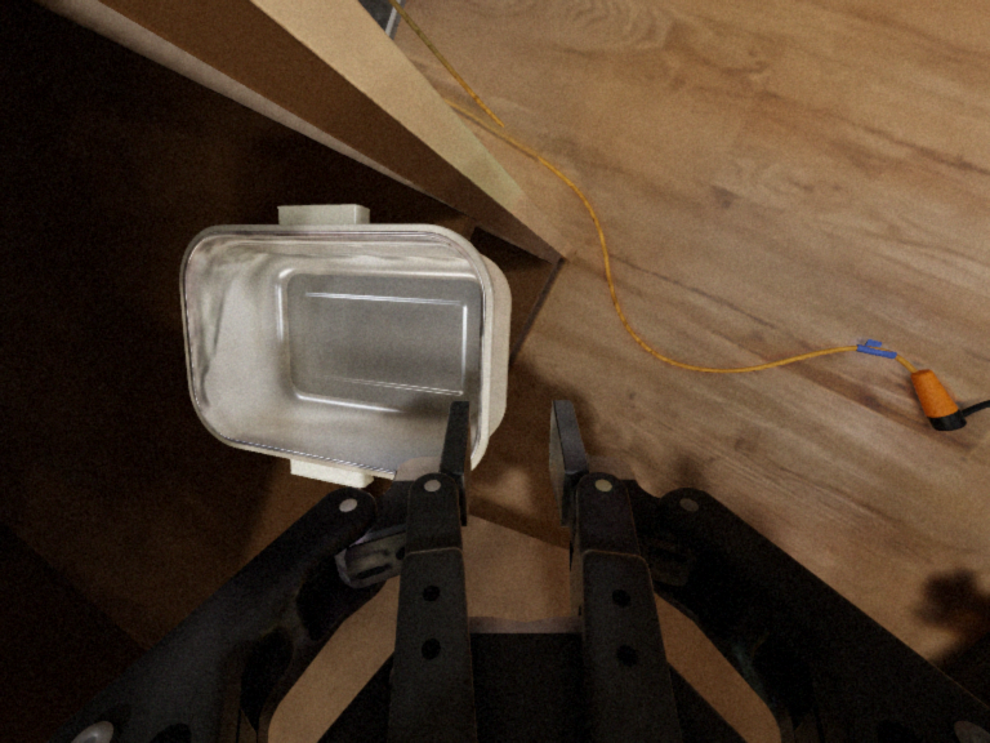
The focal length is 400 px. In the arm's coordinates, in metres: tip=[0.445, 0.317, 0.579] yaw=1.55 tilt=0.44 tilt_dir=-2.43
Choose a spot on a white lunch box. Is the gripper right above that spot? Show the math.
White lunch box: at (339, 337)
Going straight down, the gripper lands at: (598, 331)
Offset right in the picture ≈ -0.145 m
Offset up in the picture ≈ 0.019 m
Picture right, in the arm's axes = (cos(yaw), sin(yaw)) = (cos(1.55), sin(1.55)) = (0.021, 1.000)
Picture up, in the arm's axes = (-sin(yaw), cos(yaw)) = (-1.000, 0.021)
Move = offset right × picture right + offset up × picture up = -0.145 × (0.021, 1.000) + 0.019 × (-1.000, 0.021) = (-0.022, -0.145) m
Target = tip + move = (0.445, 0.317) + (-0.022, -0.145) = (0.423, 0.172) m
Distance to move = √((-0.022)² + (-0.145)²) = 0.147 m
Lined up (within 0.02 m)? 0.147 ≥ 0.02, so no
